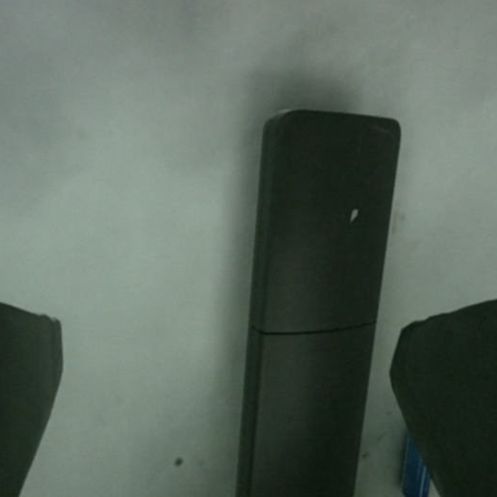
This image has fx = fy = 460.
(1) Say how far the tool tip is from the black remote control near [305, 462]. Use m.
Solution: Around 0.076 metres
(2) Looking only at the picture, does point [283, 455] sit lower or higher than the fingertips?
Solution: Lower
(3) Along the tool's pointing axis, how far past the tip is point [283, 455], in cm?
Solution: Around 2.5 centimetres
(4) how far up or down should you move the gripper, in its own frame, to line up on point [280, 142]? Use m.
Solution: 0.018 metres up
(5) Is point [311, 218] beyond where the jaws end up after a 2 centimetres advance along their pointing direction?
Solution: Yes
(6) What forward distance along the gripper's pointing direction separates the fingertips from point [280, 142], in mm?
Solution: Around 45 millimetres
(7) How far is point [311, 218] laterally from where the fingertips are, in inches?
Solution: 0.9 inches right
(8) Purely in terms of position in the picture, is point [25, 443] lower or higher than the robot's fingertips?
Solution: Lower
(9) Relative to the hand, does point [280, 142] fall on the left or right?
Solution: Right
